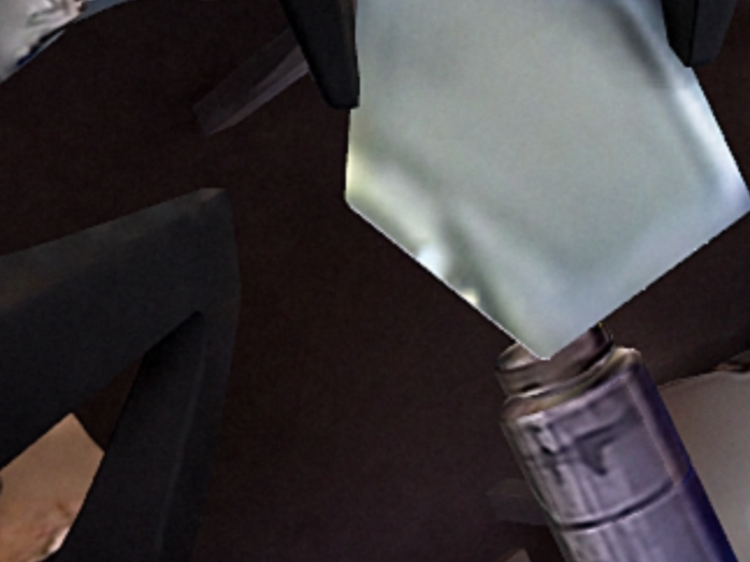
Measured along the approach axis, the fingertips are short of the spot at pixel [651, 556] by 8.6 centimeters.
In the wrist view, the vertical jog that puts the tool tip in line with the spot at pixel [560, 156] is 0.5 centimeters up.
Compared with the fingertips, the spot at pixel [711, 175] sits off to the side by 1.8 centimeters right.
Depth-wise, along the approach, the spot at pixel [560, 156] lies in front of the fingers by 1.0 centimeters.
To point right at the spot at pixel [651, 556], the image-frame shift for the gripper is down.
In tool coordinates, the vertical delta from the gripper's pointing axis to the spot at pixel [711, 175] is 0.4 centimeters up.
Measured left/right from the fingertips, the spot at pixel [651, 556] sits 3.4 centimeters right.
